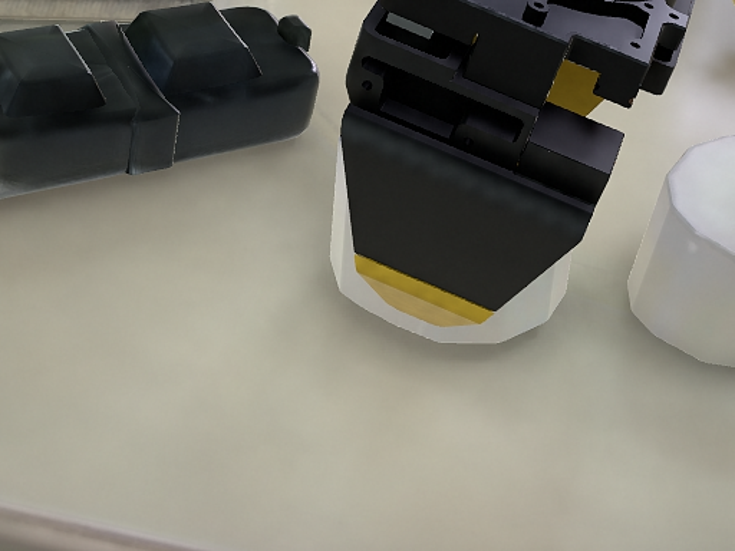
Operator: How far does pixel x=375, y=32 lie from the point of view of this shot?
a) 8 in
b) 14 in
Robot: b)
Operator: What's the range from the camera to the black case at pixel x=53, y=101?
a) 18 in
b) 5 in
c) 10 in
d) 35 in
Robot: a)
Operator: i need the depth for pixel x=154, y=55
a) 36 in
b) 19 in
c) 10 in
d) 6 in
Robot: b)
